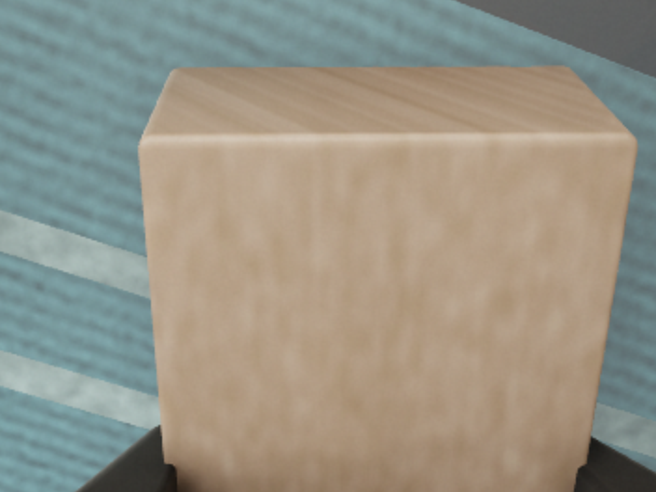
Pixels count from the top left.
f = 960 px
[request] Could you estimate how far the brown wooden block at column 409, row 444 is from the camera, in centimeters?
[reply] 6.1 cm
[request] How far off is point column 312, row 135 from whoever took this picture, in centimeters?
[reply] 5.2 cm
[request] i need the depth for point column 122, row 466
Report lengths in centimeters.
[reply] 6.0 cm
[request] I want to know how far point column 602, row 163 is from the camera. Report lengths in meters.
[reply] 0.053 m
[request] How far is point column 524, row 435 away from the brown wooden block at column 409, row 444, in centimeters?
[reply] 0.7 cm
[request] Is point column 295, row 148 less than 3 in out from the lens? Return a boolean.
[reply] true
